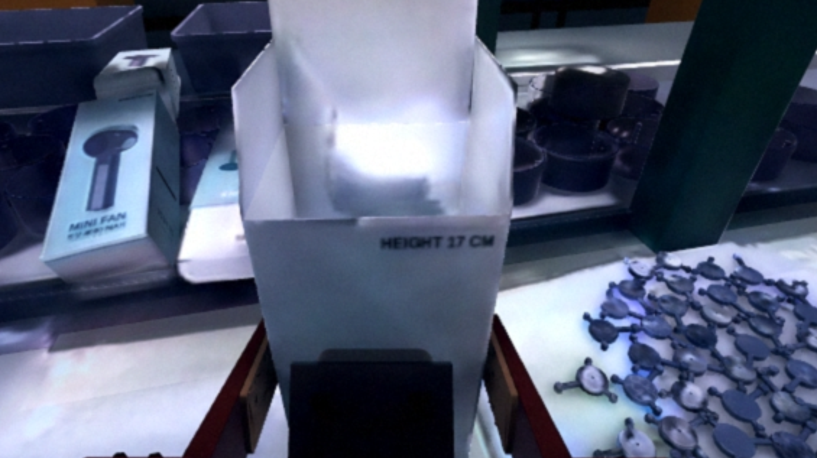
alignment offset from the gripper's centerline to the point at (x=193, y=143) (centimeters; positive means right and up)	(-23, +0)
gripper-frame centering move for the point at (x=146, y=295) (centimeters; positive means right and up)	(-18, -7)
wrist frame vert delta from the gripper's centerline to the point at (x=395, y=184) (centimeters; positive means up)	+5
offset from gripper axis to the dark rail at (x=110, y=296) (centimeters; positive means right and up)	(-20, -7)
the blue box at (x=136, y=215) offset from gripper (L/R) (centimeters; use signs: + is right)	-18
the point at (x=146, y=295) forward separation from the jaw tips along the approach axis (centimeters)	15
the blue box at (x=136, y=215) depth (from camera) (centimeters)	32
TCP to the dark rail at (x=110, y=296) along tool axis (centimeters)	14
